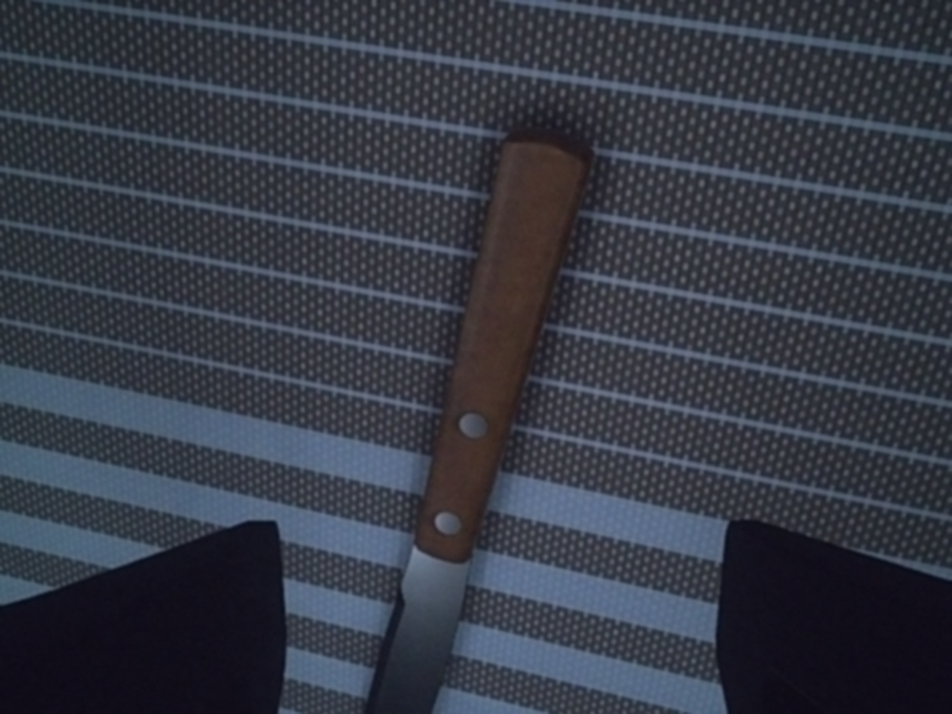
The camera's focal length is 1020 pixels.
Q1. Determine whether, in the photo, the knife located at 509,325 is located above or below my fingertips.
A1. In the photo, the knife located at 509,325 is above the fingertips.

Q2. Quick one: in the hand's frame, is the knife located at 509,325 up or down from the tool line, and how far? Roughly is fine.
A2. It's 1 cm down.

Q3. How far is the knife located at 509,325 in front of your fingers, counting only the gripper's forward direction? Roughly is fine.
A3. 11 cm ahead.

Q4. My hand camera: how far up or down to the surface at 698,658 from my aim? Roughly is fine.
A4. I'd say 10 cm down.

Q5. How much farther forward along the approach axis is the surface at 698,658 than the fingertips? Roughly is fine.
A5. The surface at 698,658 is 12 cm ahead.

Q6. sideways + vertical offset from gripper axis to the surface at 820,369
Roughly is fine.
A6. It's 7 cm to the right and 2 cm down in the gripper's frame.

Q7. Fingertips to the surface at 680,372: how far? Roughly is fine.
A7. It's 12 cm.

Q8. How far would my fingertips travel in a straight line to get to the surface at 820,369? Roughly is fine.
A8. roughly 13 cm

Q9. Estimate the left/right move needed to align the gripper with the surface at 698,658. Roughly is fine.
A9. Roughly 5 cm to the right.

